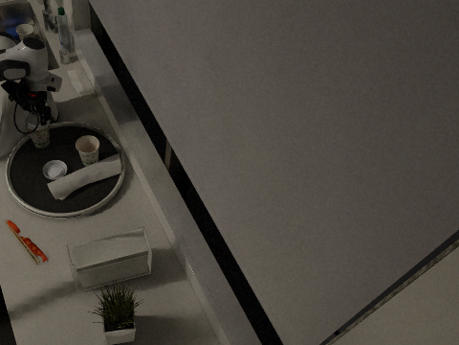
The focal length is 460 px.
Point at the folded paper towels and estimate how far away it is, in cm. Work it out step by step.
Pixel: (107, 248)
Opposite edges: (73, 259), (146, 241)
Size in pixels = sqrt((146 - 73)^2 + (259 - 241)^2) = 75 px
Real size: about 23.4 cm
Depth = focal length * real size / size in pixels = 460 * 23.4 / 75 = 143.5 cm
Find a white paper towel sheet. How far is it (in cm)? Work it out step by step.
Pixel: (112, 169)
Opposite edges: (51, 193), (120, 162)
Size in pixels = sqrt((120 - 51)^2 + (193 - 162)^2) = 76 px
Real size: about 28.8 cm
Depth = focal length * real size / size in pixels = 460 * 28.8 / 76 = 174.3 cm
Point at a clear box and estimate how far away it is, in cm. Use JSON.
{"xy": [85, 284], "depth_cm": 153.4}
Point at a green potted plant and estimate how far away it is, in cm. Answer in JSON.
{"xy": [118, 318], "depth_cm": 136.3}
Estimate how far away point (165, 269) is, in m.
1.655
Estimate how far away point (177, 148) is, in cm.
154.1
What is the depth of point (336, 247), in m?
0.878
